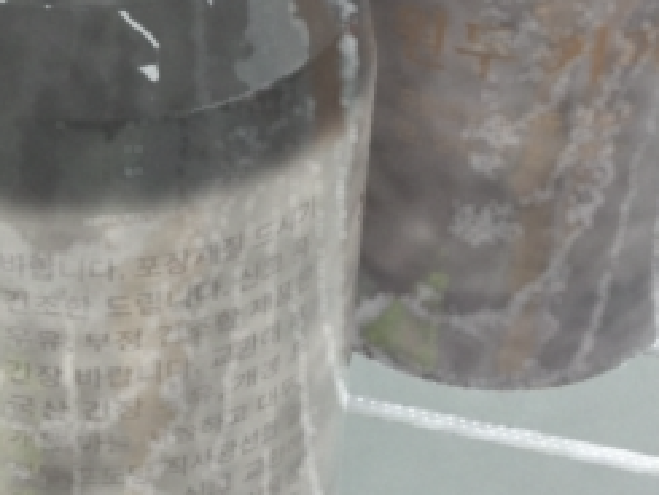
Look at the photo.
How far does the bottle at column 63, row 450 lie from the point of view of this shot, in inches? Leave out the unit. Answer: 8.7
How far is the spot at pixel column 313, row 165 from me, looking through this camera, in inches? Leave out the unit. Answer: 8.3
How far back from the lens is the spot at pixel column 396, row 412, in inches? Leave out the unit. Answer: 11.7
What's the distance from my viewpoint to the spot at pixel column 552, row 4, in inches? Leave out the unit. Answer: 10.0
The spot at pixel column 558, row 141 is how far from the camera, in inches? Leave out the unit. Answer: 10.5
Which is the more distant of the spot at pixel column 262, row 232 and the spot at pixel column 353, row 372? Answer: spot at pixel column 353, row 372
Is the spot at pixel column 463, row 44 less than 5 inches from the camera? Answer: Nope.
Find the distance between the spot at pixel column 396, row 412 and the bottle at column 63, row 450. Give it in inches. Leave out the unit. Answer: 3.4
